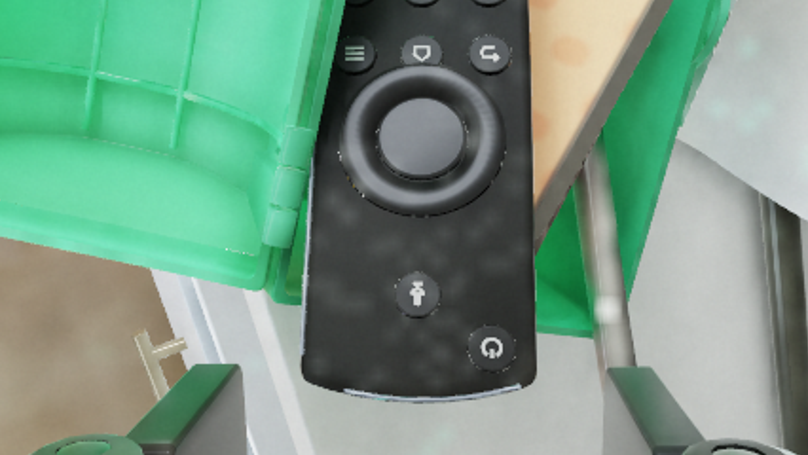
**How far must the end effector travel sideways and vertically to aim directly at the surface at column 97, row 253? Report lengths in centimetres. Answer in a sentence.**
Shift 5.6 cm left and 2.5 cm up.

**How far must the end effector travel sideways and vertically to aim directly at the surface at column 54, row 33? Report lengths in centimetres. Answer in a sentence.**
Shift 7.7 cm left and 6.4 cm up.

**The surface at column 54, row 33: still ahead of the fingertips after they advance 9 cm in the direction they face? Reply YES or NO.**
NO

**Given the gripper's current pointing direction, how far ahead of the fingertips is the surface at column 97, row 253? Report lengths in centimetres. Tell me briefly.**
1.6 cm.

